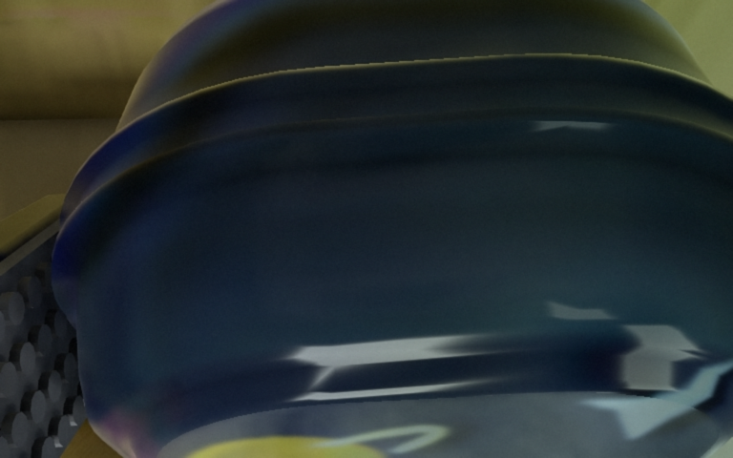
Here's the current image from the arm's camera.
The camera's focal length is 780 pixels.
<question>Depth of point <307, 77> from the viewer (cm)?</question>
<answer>I'd say 6.1 cm.</answer>
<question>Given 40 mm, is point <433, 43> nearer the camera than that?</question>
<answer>No.</answer>
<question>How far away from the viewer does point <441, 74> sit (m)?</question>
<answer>0.061 m, roughly.</answer>
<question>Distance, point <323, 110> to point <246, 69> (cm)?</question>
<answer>It's about 1.0 cm.</answer>
